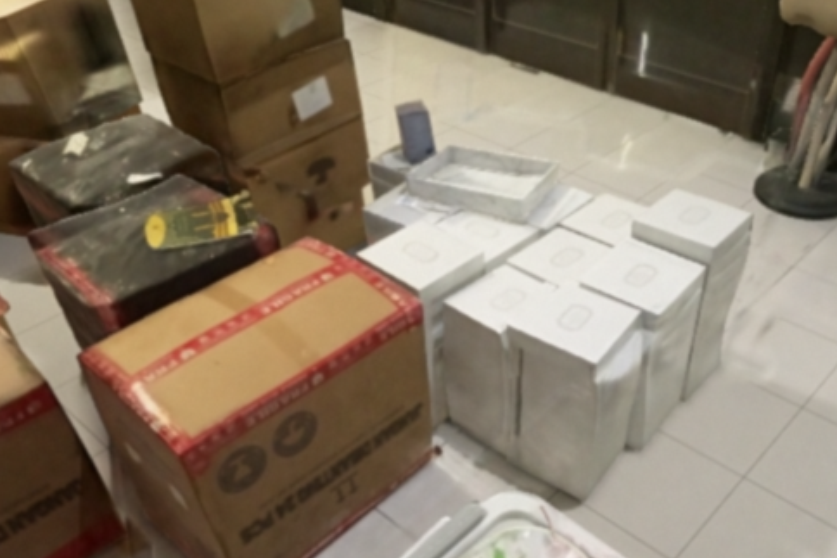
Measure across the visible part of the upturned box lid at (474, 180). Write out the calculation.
Actual span: about 35.2 cm
Edges: (409, 171), (547, 192)
Span in the image = sqrt((547 - 409)^2 + (192 - 171)^2) = 140 px
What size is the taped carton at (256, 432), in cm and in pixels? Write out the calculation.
Actual span: about 65.1 cm
Edges: (136, 493), (425, 349)
Span in the image = sqrt((425 - 136)^2 + (493 - 349)^2) = 323 px
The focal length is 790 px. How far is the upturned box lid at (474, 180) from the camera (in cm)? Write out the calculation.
Depth = focal length * actual span / span in the image = 790 * 35.2 / 140 = 198.6 cm
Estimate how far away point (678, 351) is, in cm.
179.8
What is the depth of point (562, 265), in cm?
177.2
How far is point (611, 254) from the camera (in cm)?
174.0
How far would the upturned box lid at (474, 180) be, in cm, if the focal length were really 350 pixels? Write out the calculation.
Depth = focal length * actual span / span in the image = 350 * 35.2 / 140 = 88.0 cm
